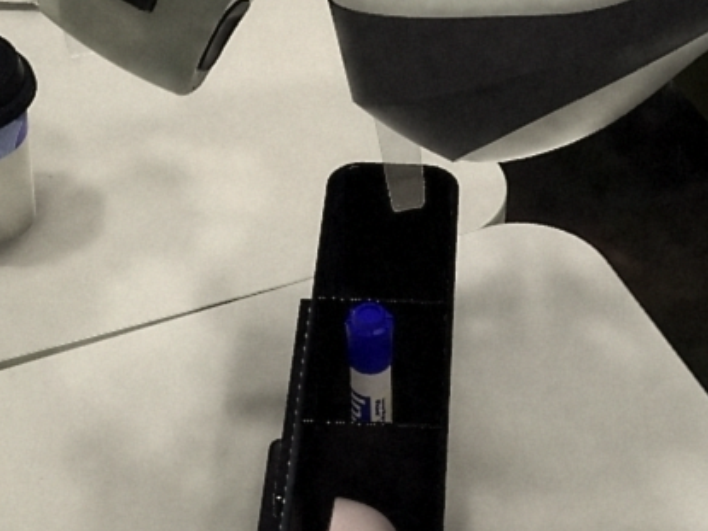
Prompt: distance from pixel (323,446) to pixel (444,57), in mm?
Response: 286 millimeters.

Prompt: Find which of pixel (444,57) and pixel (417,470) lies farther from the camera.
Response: Pixel (417,470).

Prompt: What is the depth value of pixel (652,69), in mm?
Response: 409 millimeters.

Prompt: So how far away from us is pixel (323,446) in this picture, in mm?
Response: 663 millimeters.

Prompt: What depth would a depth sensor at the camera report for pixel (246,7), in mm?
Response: 559 millimeters.

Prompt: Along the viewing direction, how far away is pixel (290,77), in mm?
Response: 1016 millimeters.

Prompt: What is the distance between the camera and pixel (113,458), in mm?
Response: 787 millimeters.

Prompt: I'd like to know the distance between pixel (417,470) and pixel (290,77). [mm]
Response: 409 millimeters.

